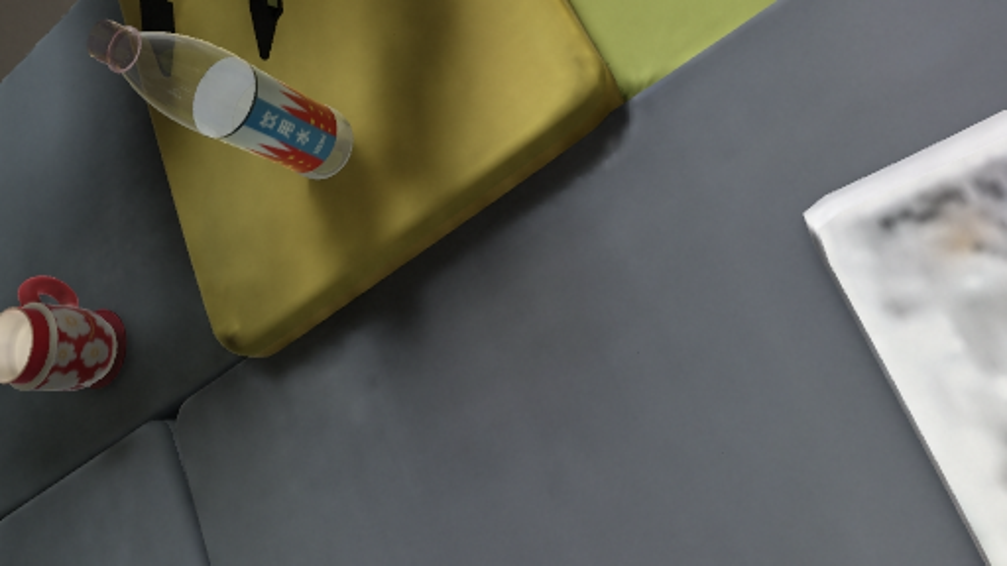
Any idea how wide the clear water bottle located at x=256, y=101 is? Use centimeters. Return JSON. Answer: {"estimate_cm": 6.3}
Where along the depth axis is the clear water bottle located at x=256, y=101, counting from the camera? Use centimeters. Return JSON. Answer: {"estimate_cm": 53.5}
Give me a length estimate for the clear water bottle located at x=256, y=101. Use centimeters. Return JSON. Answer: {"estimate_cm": 21.4}
